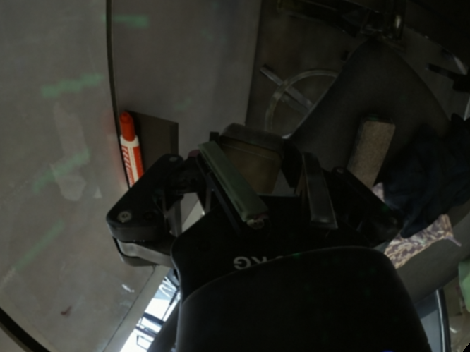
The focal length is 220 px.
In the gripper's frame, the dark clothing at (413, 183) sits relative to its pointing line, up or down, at 8 centimetres down.
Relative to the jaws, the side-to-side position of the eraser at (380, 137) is 21 centimetres right.
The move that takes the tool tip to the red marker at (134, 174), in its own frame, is 14 centimetres left, 8 centimetres down and 7 centimetres forward.
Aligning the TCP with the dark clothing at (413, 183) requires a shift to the right.
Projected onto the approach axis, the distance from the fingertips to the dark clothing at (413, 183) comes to 3 centimetres.
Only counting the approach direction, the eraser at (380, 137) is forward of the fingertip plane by 8 centimetres.
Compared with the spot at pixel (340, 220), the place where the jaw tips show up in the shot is higher.
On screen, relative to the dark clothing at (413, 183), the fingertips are higher.
